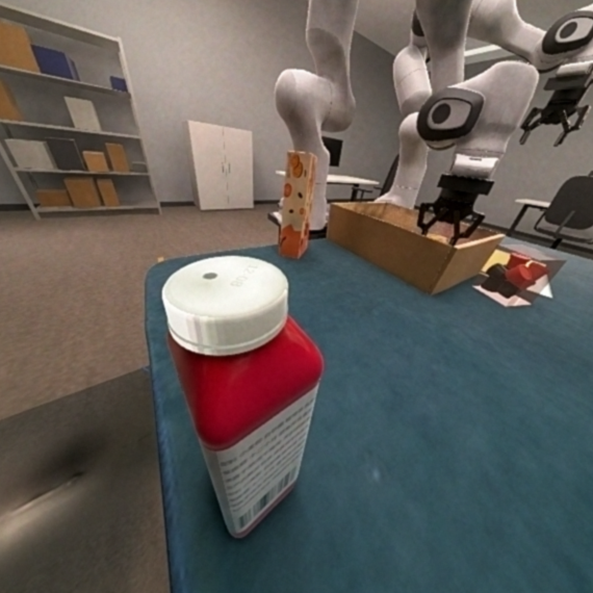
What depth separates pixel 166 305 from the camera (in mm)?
65

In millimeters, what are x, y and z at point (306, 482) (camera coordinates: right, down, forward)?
(9, 147, 181)

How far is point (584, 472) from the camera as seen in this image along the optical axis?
19.6cm

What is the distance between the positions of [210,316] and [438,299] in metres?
0.485

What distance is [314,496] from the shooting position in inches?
6.86

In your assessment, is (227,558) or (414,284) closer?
(227,558)

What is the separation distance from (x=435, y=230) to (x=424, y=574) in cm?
68.1

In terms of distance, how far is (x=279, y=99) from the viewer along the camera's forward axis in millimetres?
486

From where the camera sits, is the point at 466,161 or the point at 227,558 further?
the point at 466,161

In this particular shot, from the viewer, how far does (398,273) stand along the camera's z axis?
0.479 meters

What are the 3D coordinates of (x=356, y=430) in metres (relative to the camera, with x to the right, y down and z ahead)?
(0.060, 0.128, 0.214)

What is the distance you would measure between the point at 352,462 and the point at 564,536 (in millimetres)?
160

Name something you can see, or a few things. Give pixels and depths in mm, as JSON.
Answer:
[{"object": "snack box", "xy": [292, 211], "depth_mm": 464}, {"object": "clear box", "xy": [511, 286], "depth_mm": 409}, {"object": "cardboard box", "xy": [436, 264], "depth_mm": 400}]

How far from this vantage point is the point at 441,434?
0.216 meters

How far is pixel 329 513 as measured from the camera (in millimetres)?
167

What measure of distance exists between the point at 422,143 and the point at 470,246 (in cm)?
58.7

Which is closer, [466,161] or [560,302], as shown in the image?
[466,161]

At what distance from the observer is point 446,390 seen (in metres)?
0.255
